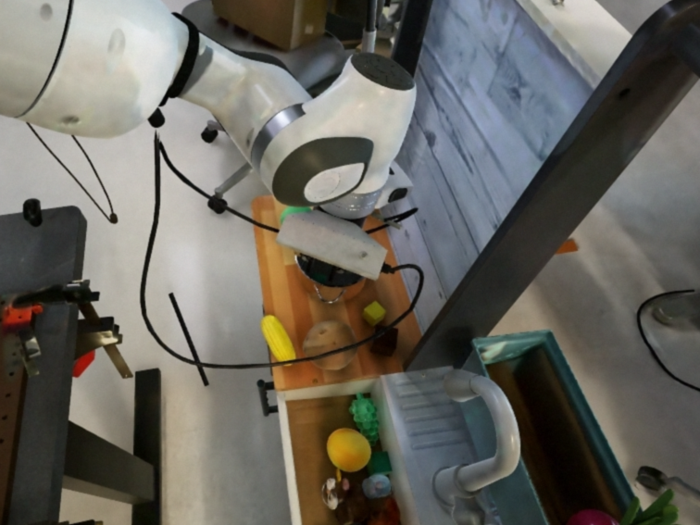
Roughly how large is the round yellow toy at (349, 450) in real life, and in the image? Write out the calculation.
Real size: about 6.6 cm
Edge pixels: (332, 433), (364, 466)
Size in pixels = sqrt((364 - 332)^2 + (466 - 433)^2) = 46 px
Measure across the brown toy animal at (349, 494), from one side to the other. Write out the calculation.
Real size: about 5.8 cm
Edge pixels: (330, 508), (362, 486)
Size in pixels = sqrt((362 - 330)^2 + (508 - 486)^2) = 39 px
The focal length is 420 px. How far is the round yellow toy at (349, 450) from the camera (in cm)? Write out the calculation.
Distance from the camera = focal length * real size / size in pixels = 420 * 6.6 / 46 = 60.3 cm
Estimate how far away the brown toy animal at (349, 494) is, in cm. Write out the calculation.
Distance from the camera = focal length * real size / size in pixels = 420 * 5.8 / 39 = 62.5 cm
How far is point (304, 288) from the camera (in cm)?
72.7
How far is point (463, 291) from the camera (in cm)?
45.8
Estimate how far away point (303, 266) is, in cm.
75.7
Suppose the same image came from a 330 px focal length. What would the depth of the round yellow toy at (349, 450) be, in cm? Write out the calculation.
Distance from the camera = focal length * real size / size in pixels = 330 * 6.6 / 46 = 47.3 cm
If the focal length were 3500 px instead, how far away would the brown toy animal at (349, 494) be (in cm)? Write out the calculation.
Distance from the camera = focal length * real size / size in pixels = 3500 * 5.8 / 39 = 520.5 cm
